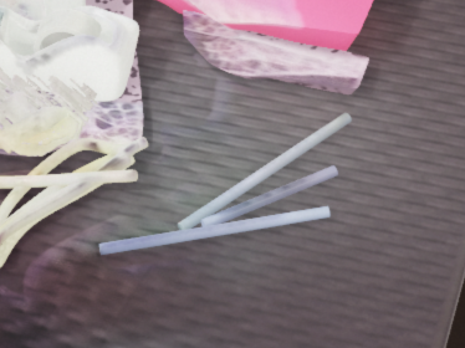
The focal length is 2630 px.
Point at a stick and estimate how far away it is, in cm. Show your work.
Location: (287, 189)
Edge pixels: (201, 225), (336, 169)
Span in pixels = √((336 - 201)² + (225 - 169)²) = 146 px
Physical span ≈ 10.4 cm
Depth = focal length · physical span / span in pixels = 2630 · 10.4 / 146 = 187.3 cm
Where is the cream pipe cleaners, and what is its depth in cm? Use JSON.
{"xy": [45, 203], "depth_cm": 177.2}
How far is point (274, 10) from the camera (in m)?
1.865
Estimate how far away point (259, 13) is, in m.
1.867
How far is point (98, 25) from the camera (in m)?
1.853
